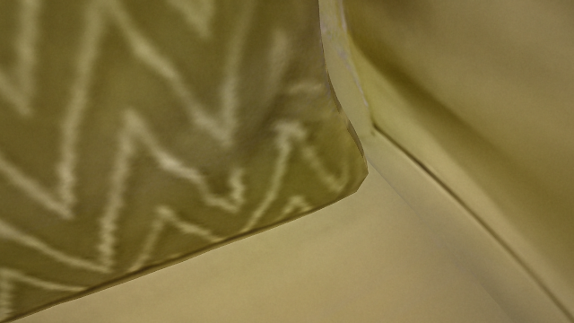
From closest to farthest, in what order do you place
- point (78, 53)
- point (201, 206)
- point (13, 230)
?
point (78, 53) → point (13, 230) → point (201, 206)

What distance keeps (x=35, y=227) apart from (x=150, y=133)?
0.170 feet

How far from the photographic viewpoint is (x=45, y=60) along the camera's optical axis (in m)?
0.158

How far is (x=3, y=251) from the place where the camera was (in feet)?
0.612

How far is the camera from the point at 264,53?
192 millimetres

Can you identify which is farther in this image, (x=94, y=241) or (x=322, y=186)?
(x=322, y=186)

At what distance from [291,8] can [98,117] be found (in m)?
0.082

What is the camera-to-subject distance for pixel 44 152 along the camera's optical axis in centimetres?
16.9

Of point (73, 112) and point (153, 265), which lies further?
point (153, 265)

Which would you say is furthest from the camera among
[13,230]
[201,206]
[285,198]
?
[285,198]

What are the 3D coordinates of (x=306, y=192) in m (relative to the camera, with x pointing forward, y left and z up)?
(0.237, -0.008, -0.014)

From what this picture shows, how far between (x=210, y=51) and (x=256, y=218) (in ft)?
0.280

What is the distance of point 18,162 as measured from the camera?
0.168 meters

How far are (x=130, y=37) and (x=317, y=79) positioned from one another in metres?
0.087

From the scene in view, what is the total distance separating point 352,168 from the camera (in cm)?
25.7

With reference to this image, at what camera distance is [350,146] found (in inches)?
9.96

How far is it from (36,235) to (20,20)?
74 millimetres

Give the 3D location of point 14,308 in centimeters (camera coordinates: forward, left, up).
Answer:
(21.9, 11.0, -5.9)

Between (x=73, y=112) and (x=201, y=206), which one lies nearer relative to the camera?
(x=73, y=112)

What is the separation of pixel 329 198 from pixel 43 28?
5.82 inches

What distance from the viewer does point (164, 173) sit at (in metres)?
0.187

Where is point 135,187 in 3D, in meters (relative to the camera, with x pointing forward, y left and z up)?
(0.187, 0.052, -0.009)

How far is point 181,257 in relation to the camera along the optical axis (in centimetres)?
24.1
